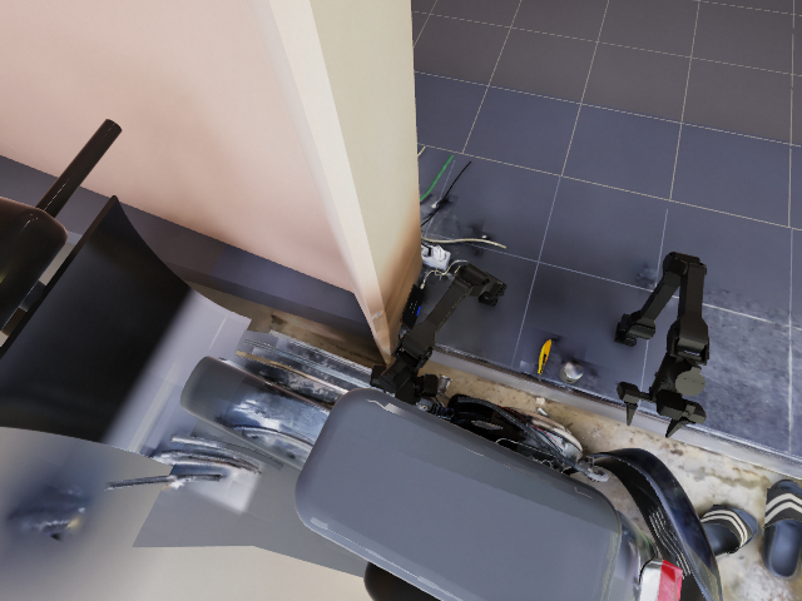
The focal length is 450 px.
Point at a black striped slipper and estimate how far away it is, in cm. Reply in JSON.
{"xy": [783, 547], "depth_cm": 135.2}
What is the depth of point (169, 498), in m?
1.308
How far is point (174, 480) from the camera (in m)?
1.314
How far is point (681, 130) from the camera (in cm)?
184.8
